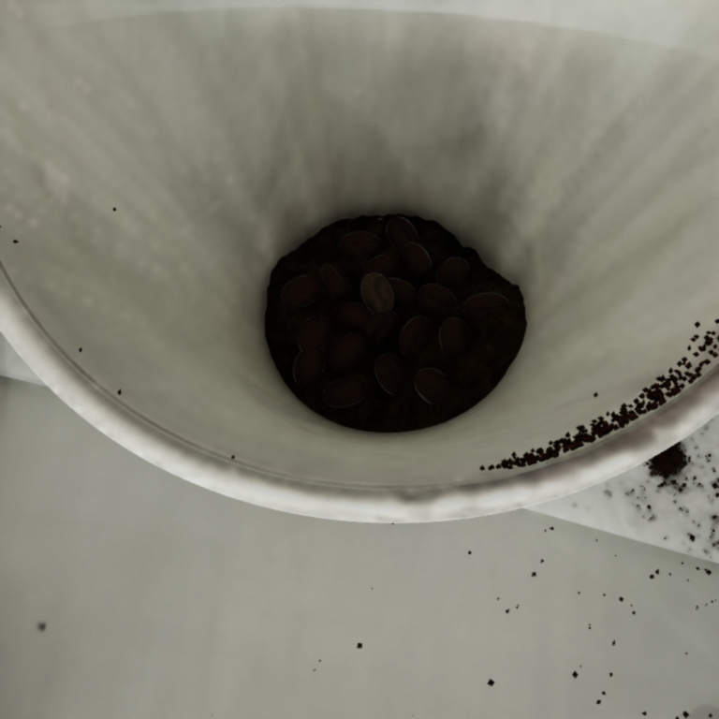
> How much deeper does the coffee bean at 377,288 sit in the image than pixel 373,92? I need it in centimeters.
About 2.8 centimetres further away.
> Depth reading at pixel 374,535? I need it in centimeters.
Pixel 374,535 sits about 16.0 centimetres away.
> When you look at this picture and think about how far things are from the camera, which would you say is nearer, pixel 376,452 or pixel 404,662?
Pixel 376,452 is nearer the lens.
> the depth at pixel 604,202? I need it in centimeters.
I'd say 10.1 centimetres.
> What depth would a depth sensor at the camera report for pixel 400,298? I need it in centimeters.
15.2 centimetres, roughly.
> distance from camera to pixel 491,271? I need it in centimeters.
Close to 15.6 centimetres.
